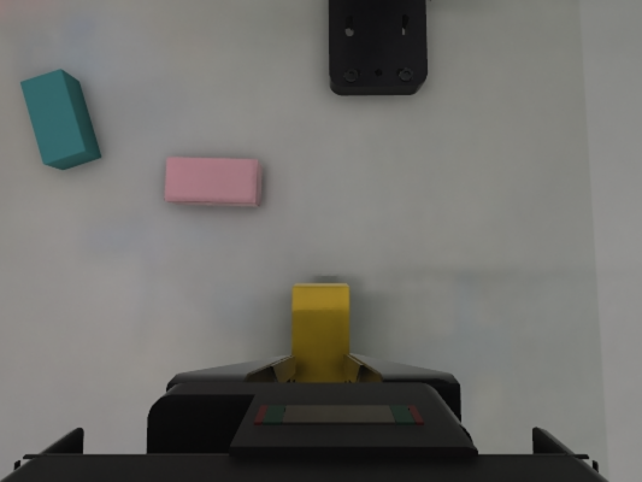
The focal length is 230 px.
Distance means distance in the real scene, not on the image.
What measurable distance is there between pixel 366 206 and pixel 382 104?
0.256 ft

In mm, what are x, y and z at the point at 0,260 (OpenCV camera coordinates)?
(-232, 14, 178)

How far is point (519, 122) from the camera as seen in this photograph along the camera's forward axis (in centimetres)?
16.8

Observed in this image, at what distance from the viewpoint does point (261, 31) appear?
0.585 ft

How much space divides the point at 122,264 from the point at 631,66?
0.405 metres

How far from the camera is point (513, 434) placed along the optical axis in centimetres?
15.8

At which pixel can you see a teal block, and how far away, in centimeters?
[63, 107], 16.8 centimeters

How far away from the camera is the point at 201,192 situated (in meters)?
0.162

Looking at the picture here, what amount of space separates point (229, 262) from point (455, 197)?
172mm

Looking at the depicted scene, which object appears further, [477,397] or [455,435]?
[477,397]

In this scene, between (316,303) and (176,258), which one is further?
(176,258)

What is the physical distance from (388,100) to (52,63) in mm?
255

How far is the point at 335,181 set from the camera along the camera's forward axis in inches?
6.74

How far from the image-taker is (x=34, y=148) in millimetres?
181

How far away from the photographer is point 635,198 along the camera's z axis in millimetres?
162

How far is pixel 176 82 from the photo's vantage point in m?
0.179

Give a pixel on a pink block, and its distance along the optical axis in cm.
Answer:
(239, 184), 16.1 cm

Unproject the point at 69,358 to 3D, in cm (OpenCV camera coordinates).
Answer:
(-17.8, 8.3, 17.3)

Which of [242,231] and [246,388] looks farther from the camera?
[242,231]
